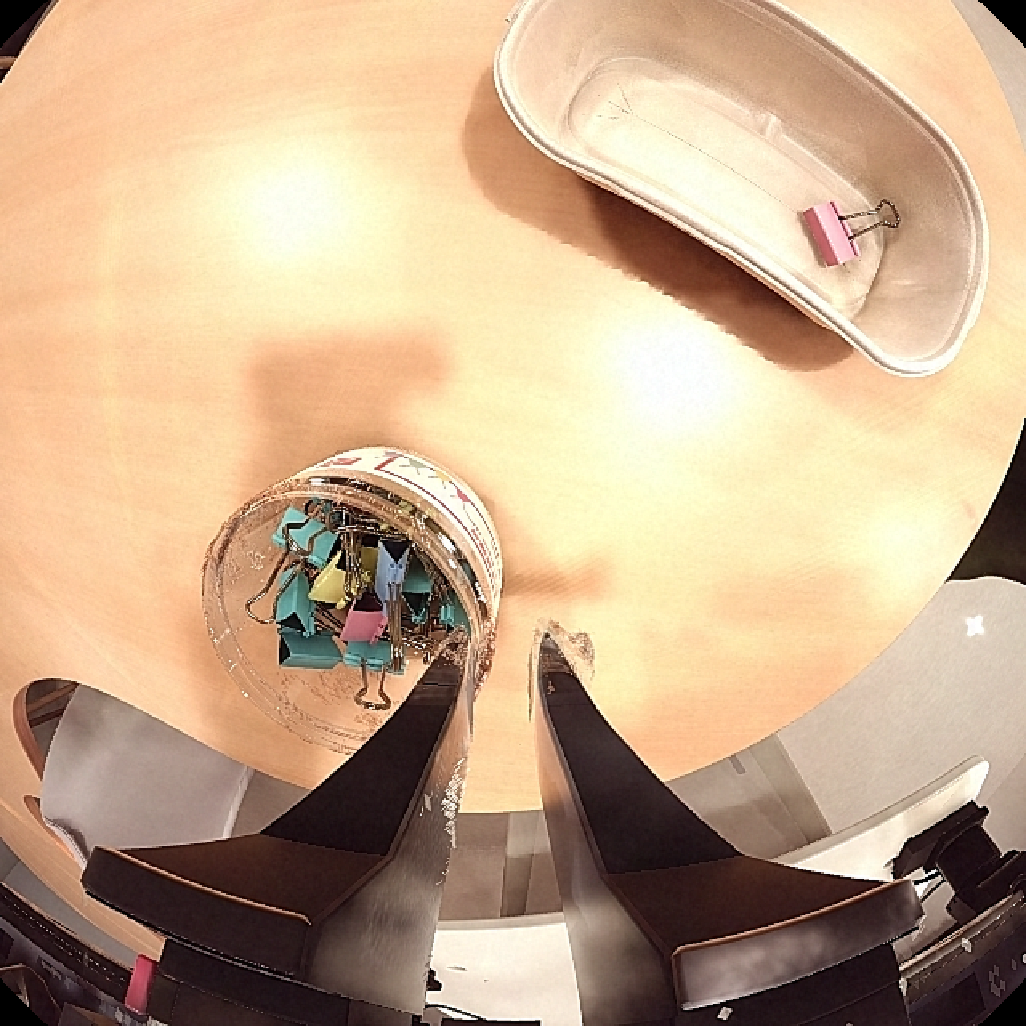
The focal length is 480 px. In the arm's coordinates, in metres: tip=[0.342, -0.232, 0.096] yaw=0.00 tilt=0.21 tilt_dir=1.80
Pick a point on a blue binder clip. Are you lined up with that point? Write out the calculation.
Blue binder clip: at (387, 593)
Spot straight below the gripper: (518, 516)
Gap right in the picture ≈ -0.046 m
Gap up in the picture ≈ -0.019 m
Picture right, in the arm's axes = (cos(yaw), sin(yaw)) = (cos(0.00), sin(0.00)) = (1.000, 0.000)
Picture up, in the arm's axes = (-sin(yaw), cos(yaw)) = (0.000, 1.000)
Move = gap right × picture right + gap up × picture up = -0.046 × (1.000, 0.000) + (-0.019) × (0.000, 1.000) = (-0.046, -0.019) m
Target = tip + move = (0.342, -0.232) + (-0.046, -0.019) = (0.296, -0.251) m
Distance to move = √((-0.046)² + (-0.019)²) = 0.050 m
Lined up (within 0.02 m)? 0.050 ≥ 0.02, so no
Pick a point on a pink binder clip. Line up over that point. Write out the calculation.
Pink binder clip: at (823, 217)
Spot straight below the gripper: (518, 516)
Gap right in the picture ≈ 0.122 m
Gap up in the picture ≈ 0.130 m
Picture right, in the arm's axes = (cos(yaw), sin(yaw)) = (cos(0.00), sin(0.00)) = (1.000, 0.000)
Picture up, in the arm's axes = (-sin(yaw), cos(yaw)) = (0.000, 1.000)
Move = gap right × picture right + gap up × picture up = 0.122 × (1.000, 0.000) + 0.130 × (0.000, 1.000) = (0.122, 0.130) m
Target = tip + move = (0.342, -0.232) + (0.122, 0.130) = (0.464, -0.102) m
Distance to move = √(0.122² + 0.130²) = 0.178 m
Lined up already (within 0.02 m)? 0.178 ≥ 0.02, so no
